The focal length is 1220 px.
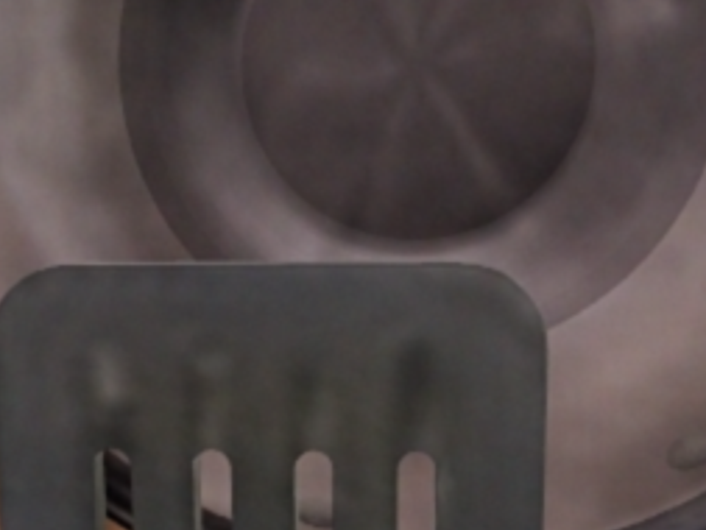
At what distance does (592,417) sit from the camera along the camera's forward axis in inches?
4.66

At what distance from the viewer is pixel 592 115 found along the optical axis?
129 mm

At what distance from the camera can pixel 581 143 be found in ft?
0.423

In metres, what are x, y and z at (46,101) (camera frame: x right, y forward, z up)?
(-0.030, 0.120, 0.016)

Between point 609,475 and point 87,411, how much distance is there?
0.182ft

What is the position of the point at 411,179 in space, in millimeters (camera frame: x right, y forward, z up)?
(6, 130, 9)

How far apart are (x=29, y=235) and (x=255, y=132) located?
2.8cm

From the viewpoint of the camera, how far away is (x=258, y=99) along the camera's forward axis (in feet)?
0.424

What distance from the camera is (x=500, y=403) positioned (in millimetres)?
73

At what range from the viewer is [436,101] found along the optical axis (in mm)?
129

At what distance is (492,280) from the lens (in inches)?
2.83

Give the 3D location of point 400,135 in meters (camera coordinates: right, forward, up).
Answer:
(0.005, 0.129, 0.013)

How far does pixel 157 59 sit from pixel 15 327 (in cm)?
6.0

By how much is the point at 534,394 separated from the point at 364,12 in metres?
0.066

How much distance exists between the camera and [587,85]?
129 mm

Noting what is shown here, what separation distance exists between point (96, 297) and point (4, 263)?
41mm

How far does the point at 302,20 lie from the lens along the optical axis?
12.9 centimetres
